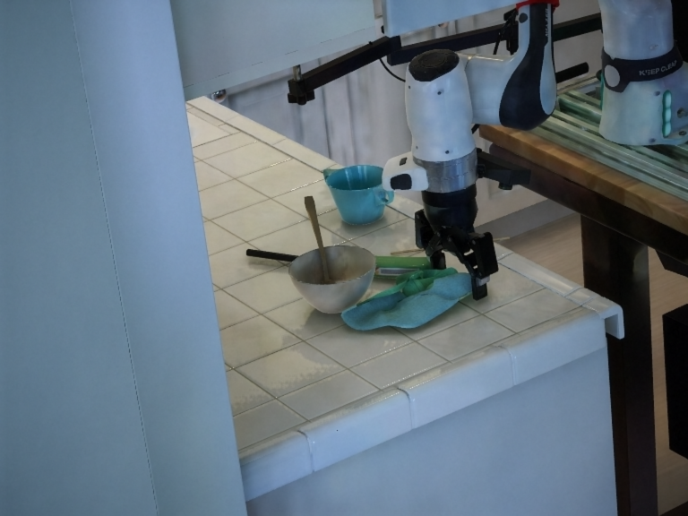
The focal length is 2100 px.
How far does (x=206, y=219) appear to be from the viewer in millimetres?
3293

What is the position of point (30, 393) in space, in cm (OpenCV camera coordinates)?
(-35.1, 15.2, 235.9)

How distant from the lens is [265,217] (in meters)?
3.27

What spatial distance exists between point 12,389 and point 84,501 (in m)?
0.18

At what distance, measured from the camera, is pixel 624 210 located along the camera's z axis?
131.60 inches

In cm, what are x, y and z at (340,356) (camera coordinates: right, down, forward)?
(-0.4, 13.2, 283.4)

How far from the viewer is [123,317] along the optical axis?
2396mm

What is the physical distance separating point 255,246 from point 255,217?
108 mm

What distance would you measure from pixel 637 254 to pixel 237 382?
0.92 meters

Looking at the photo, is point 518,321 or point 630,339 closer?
point 518,321

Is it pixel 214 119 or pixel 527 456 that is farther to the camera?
pixel 214 119

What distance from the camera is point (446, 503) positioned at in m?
2.83

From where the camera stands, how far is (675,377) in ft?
12.98

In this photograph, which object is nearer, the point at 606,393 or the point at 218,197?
the point at 606,393

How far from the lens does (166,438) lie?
8.140 ft

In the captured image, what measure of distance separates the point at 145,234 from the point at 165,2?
266 millimetres

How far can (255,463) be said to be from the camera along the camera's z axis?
2.61 meters
